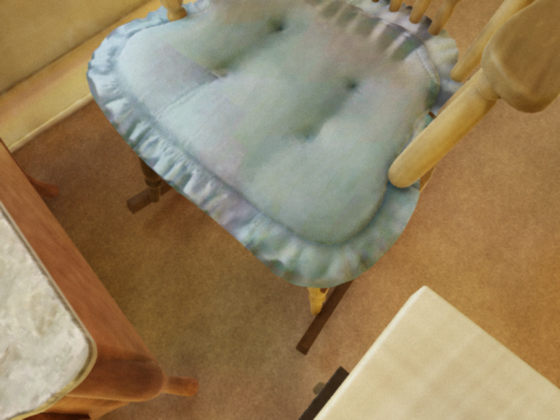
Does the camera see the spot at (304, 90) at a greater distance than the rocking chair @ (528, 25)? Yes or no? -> yes
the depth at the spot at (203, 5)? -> The camera is 689 mm from the spot at (203, 5).
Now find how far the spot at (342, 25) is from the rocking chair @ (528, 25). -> It comes to 339 mm.
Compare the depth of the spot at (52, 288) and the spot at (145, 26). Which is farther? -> The spot at (145, 26) is the more distant one.
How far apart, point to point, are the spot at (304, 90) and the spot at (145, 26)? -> ~256 mm
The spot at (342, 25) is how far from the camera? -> It's about 664 mm away.
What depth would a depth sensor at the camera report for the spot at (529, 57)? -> That's 346 mm.
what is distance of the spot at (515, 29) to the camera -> About 359 mm from the camera.
